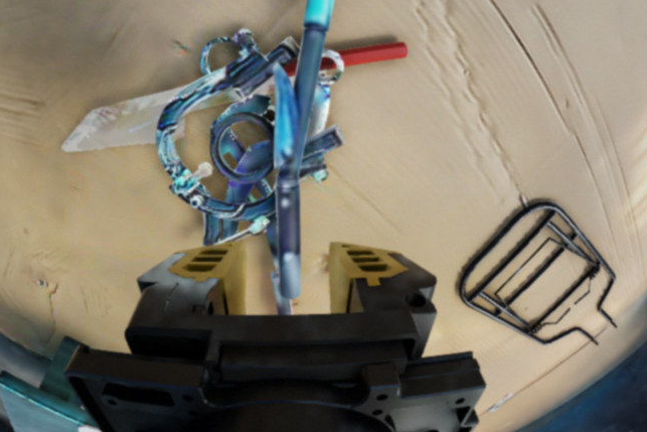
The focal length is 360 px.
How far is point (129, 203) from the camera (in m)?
0.28
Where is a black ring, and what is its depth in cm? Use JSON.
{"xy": [225, 168], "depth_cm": 23.3}
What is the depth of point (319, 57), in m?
0.19
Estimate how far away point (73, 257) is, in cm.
31.4
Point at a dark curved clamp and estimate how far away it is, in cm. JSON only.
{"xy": [236, 74], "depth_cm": 20.6}
